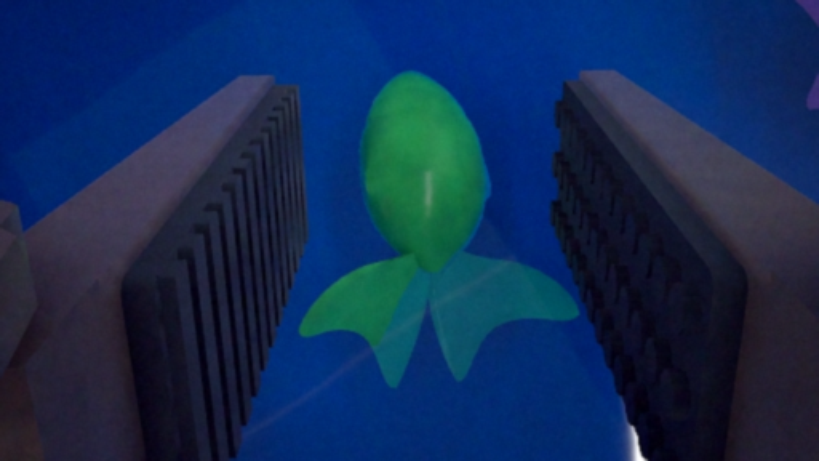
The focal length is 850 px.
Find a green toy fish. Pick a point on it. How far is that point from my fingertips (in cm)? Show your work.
Where the fingertips would meet: at (427, 162), depth ≈ 10.0 cm
Green toy fish: at (426, 183), depth ≈ 10.0 cm
Ahead = object depth - fingertip depth = 10.0 - 10.0 = 0.0 cm
Right of the fingertips ≈ 0.0 cm
Down from the fingertips ≈ 0.3 cm
Distance = √(ahead² + right² + down²) = √(0.0² + 0.0² + 0.3²) = 0.3 cm
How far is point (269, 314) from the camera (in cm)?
7.7
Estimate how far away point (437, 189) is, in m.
0.100
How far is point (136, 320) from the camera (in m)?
0.049
